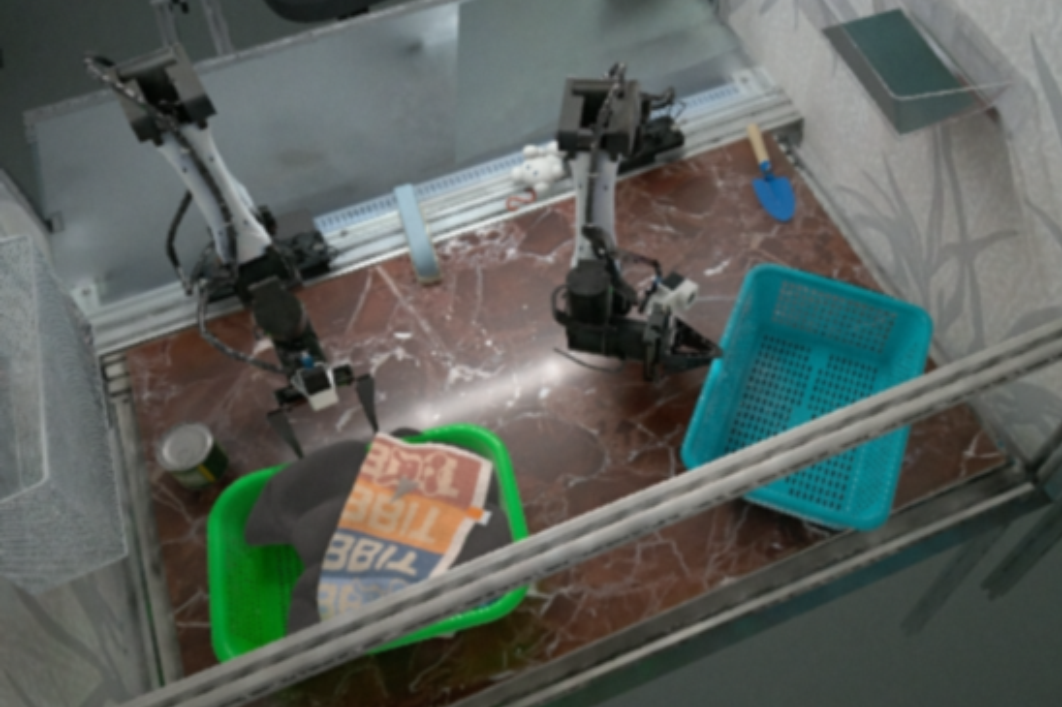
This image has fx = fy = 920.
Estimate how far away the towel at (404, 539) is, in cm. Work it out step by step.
Real size ≈ 14.7 cm
Opposite edges: (341, 514), (453, 559)
Size in the image = sqrt((453 - 341)^2 + (559 - 514)^2) = 121 px
Depth = focal length * real size / size in the image = 920 * 14.7 / 121 = 111.8 cm
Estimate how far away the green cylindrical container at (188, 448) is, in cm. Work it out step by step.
Real size ≈ 9.5 cm
Opposite edges: (167, 430), (218, 481)
Size in the image = sqrt((218 - 167)^2 + (481 - 430)^2) = 72 px
Depth = focal length * real size / size in the image = 920 * 9.5 / 72 = 121.4 cm
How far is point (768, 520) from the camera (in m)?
1.213
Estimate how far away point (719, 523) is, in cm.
121.2
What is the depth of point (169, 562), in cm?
120.6
